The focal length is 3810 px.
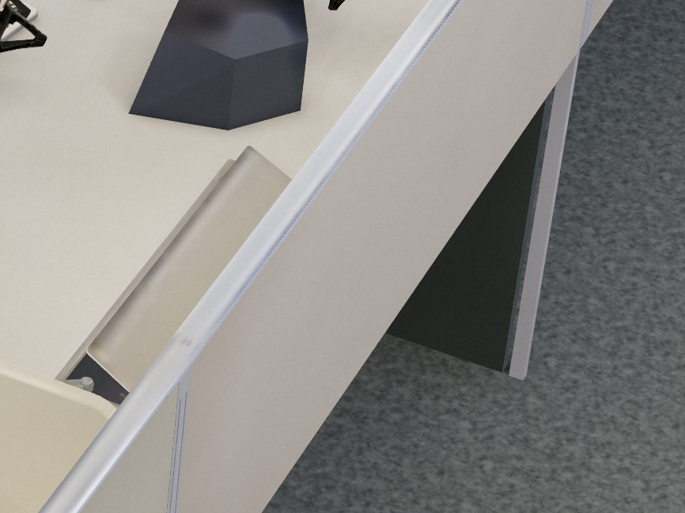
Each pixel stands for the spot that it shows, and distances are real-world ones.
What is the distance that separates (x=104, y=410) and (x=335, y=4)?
98.9 centimetres

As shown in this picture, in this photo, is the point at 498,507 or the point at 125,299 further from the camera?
the point at 498,507

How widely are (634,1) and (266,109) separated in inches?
70.69

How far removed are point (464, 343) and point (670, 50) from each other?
3.065 feet

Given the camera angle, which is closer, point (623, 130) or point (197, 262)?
point (197, 262)

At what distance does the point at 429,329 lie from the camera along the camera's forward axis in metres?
5.629

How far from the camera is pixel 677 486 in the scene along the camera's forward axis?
17.893 ft

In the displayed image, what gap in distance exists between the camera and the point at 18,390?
13.184 feet

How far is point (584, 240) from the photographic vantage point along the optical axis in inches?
232.16

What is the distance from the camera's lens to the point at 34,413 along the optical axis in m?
4.028

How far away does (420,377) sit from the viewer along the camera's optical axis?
5593 millimetres

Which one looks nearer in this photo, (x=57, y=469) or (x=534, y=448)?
(x=57, y=469)

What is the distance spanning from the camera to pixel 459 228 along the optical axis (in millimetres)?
5503

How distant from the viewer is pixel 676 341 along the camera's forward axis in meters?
5.719

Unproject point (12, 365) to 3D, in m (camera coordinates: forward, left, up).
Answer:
(4.027, 0.348, -0.115)

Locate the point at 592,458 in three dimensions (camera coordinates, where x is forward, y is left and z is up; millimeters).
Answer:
(5484, -359, -291)

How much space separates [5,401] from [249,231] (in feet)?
1.985

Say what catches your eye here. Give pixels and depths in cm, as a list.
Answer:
- dark box (241, 69): 470.2 cm
